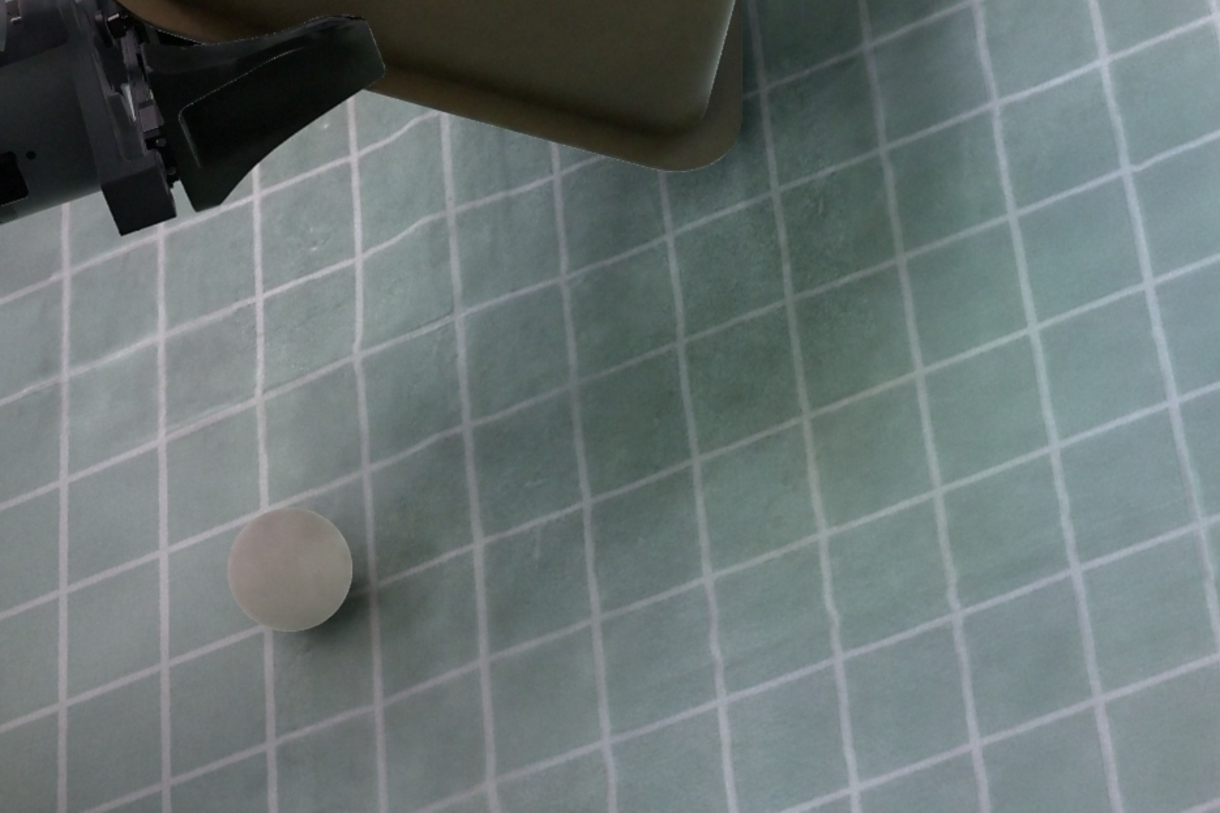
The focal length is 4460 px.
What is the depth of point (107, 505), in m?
1.534
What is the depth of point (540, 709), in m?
1.395
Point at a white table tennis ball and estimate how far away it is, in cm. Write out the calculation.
Pixel: (313, 567)
Edge pixels: (290, 507), (290, 631)
Size in pixels = 631 - 507 = 124 px
Actual size: about 4.0 cm
Depth = focal length * actual size / size in pixels = 4460 * 4.0 / 124 = 143.9 cm
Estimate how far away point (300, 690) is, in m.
1.446
